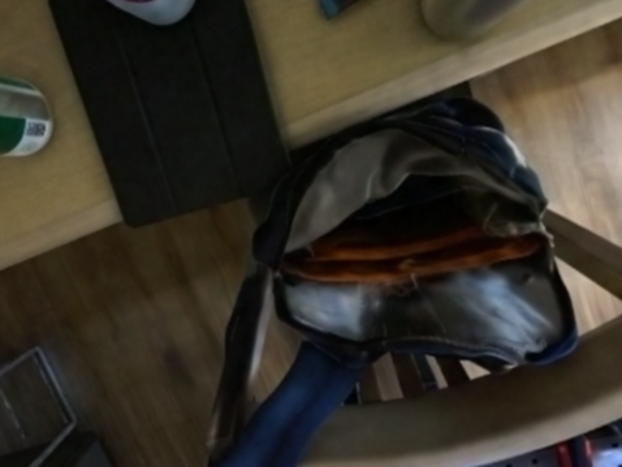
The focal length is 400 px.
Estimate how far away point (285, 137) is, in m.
0.406
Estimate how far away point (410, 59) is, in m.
0.375
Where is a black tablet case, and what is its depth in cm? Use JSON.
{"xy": [182, 107], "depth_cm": 40.0}
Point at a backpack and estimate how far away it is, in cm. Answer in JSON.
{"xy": [454, 271], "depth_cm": 39.8}
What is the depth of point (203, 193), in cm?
41.5
